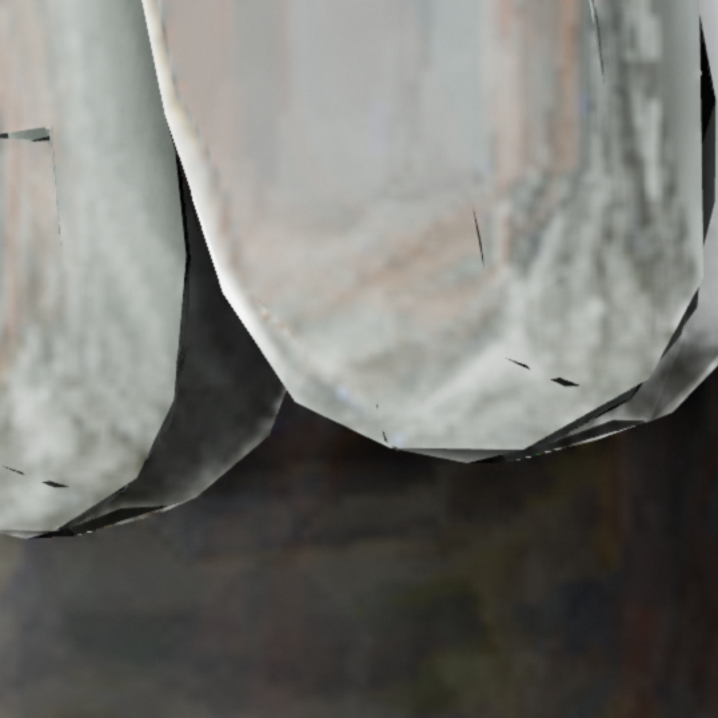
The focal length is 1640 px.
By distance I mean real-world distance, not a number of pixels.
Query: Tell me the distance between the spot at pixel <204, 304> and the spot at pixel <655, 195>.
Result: 21 millimetres
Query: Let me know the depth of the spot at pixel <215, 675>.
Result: 85 millimetres
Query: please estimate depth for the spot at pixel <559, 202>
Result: 43 millimetres
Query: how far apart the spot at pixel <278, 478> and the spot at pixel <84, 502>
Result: 33 millimetres
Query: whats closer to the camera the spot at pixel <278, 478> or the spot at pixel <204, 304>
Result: The spot at pixel <204, 304>
